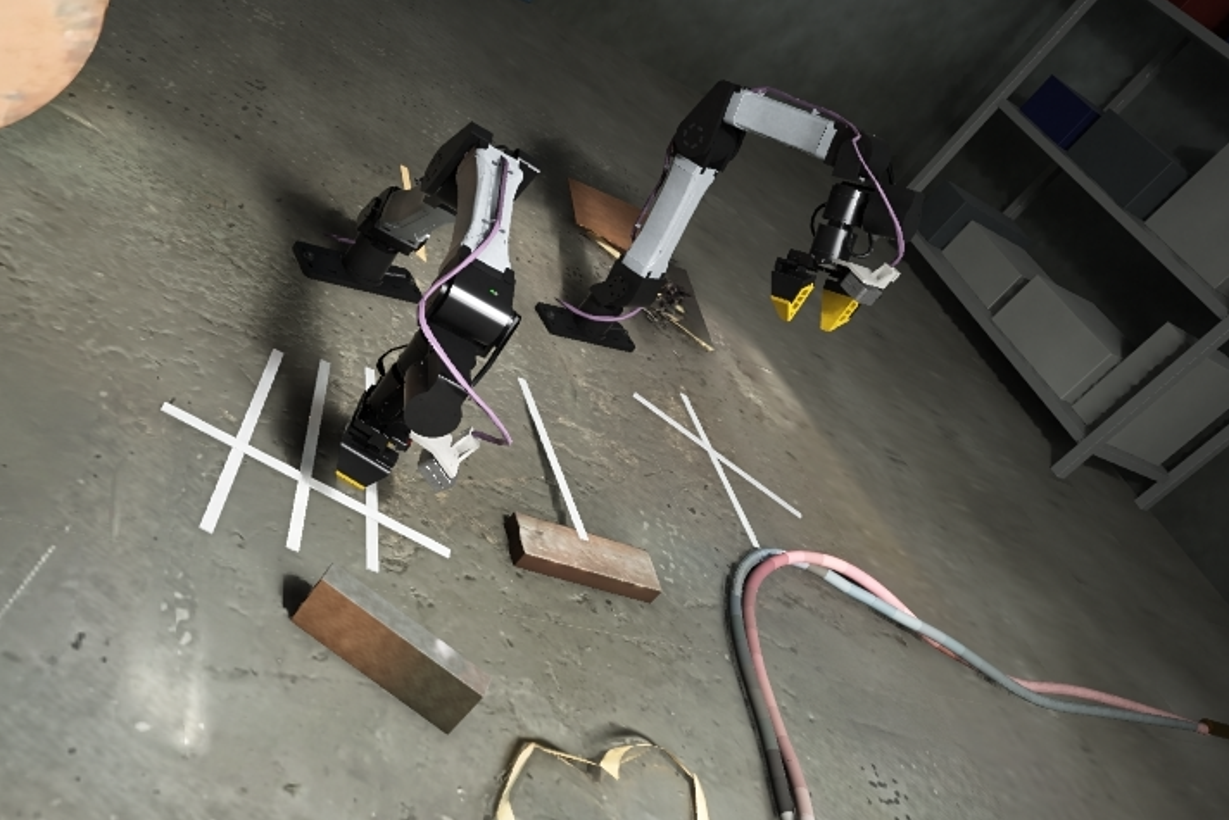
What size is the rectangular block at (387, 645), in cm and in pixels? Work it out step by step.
Actual size: about 19.1 cm
Endpoints: (311, 590), (472, 708)
Size in the image = sqrt((472 - 311)^2 + (708 - 590)^2) = 200 px
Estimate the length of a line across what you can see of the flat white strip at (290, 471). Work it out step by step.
Actual size: about 35.6 cm
Endpoints: (162, 405), (448, 553)
Size in the image = sqrt((448 - 162)^2 + (553 - 405)^2) = 322 px
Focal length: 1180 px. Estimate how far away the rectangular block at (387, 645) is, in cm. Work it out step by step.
Distance from the camera = focal length * actual size / size in the image = 1180 * 19.1 / 200 = 112.7 cm
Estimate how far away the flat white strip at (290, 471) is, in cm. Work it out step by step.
Distance from the camera = focal length * actual size / size in the image = 1180 * 35.6 / 322 = 130.5 cm
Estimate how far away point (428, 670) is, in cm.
112.7
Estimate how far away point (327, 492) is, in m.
1.31
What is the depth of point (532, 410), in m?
1.69
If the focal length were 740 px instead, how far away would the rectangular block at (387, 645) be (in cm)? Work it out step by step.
Distance from the camera = focal length * actual size / size in the image = 740 * 19.1 / 200 = 70.7 cm
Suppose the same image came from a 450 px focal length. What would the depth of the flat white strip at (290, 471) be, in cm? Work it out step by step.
Distance from the camera = focal length * actual size / size in the image = 450 * 35.6 / 322 = 49.8 cm
